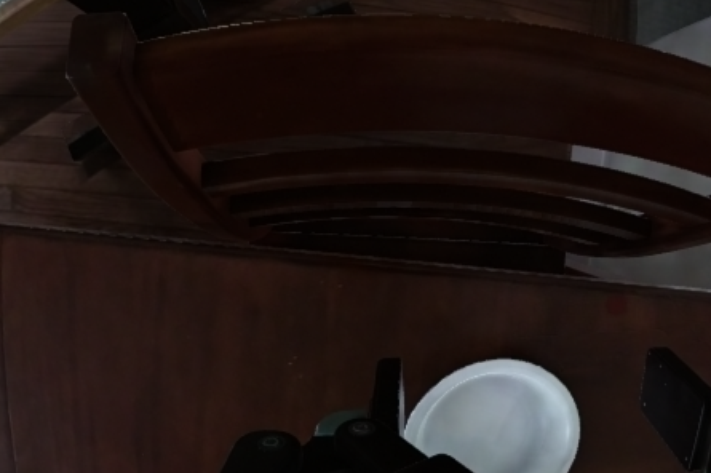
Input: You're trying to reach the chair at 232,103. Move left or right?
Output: Left
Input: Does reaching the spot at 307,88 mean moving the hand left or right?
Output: Left
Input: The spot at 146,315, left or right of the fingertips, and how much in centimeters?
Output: Left: 23.1 centimeters
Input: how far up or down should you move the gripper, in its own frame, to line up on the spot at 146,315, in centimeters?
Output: Down: 6.1 centimeters
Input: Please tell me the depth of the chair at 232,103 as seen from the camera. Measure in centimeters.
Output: 23.6 centimeters
